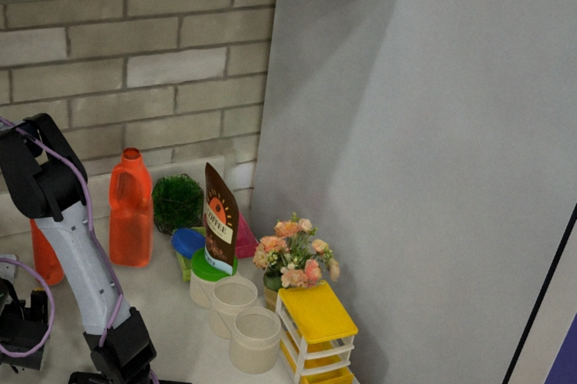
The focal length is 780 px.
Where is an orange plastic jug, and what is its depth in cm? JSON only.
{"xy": [133, 195], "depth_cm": 144.4}
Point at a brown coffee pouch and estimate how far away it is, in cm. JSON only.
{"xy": [217, 213], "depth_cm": 136.3}
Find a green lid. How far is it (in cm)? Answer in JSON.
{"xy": [214, 274], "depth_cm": 139.1}
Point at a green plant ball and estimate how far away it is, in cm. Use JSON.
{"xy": [171, 201], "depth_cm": 156.1}
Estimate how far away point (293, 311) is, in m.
1.28
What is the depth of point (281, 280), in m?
1.37
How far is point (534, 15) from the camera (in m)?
0.92
